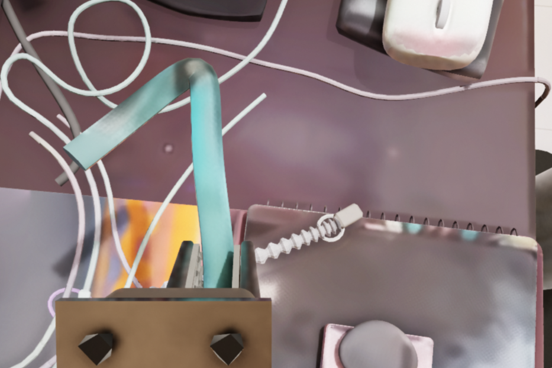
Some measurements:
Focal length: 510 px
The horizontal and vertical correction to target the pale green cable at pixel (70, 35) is 11 cm to the left and 5 cm up.
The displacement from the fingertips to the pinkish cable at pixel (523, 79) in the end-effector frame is 19 cm to the right, 3 cm up and 19 cm forward.
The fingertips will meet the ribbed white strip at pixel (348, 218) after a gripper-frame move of 7 cm to the right, 4 cm down and 12 cm forward.
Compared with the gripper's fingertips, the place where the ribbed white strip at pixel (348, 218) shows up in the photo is higher.
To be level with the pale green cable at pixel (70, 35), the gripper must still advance 21 cm.
